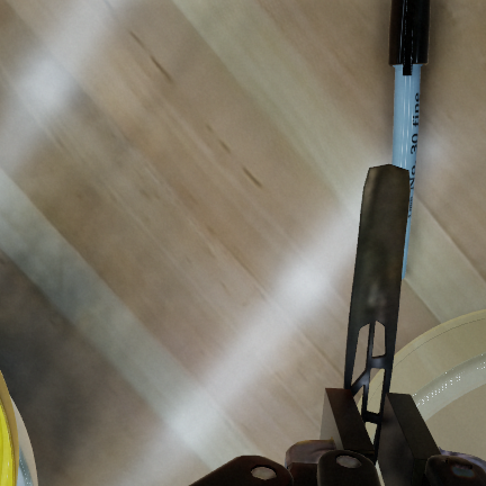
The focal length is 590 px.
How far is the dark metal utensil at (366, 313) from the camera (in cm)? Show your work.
Physical span ≈ 1.3 cm
Opposite edges: (349, 312), (398, 317)
Span in the image = √((398 − 349)² + (317 − 312)²) = 49 px
Distance from the camera = focal length × physical span ÷ span in the image = 590 × 1.3 ÷ 49 = 15.7 cm
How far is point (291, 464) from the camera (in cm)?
12.9
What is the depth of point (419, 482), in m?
0.13
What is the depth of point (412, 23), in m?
0.22
